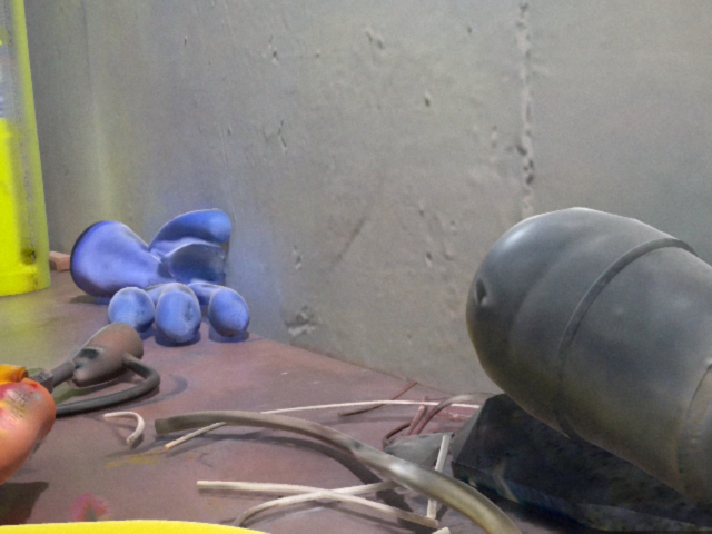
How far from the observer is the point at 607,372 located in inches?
9.74

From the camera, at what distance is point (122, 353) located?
454 millimetres

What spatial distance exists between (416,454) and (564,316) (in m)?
0.088

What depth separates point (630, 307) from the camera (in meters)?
0.248

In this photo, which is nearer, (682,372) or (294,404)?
(682,372)

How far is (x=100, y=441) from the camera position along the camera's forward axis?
36.9cm

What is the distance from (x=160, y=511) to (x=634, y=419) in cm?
14.4

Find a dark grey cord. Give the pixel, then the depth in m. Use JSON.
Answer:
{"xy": [60, 373], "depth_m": 0.424}

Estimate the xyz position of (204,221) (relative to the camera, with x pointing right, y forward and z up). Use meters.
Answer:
(-0.092, 0.591, 0.027)

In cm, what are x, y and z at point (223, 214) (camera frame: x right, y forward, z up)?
(-8.0, 58.6, 3.2)

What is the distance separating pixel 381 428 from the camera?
0.362 meters

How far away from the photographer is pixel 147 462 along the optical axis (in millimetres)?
342

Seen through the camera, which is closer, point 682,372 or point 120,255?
point 682,372

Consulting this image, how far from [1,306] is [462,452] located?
0.479m

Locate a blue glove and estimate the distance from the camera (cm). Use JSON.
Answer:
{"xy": [189, 273], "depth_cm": 60.0}

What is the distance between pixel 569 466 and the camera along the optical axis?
276mm

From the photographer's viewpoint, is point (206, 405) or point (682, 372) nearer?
point (682, 372)

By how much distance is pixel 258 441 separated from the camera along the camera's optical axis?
1.172 ft

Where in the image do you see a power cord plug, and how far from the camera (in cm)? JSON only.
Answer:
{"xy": [107, 367], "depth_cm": 44.4}

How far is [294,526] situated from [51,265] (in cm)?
63.2
